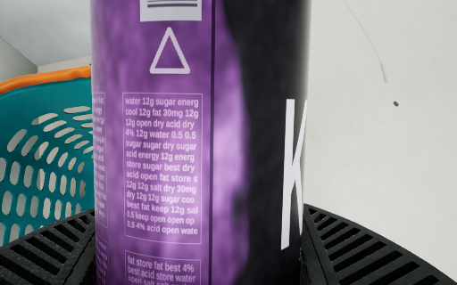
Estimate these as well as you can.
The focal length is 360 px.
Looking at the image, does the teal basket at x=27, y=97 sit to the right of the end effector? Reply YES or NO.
NO
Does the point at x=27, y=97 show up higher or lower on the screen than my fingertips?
Higher
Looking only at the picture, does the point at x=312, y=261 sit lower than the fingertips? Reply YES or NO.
YES
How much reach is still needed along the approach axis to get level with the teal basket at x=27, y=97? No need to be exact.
Approximately 22 cm
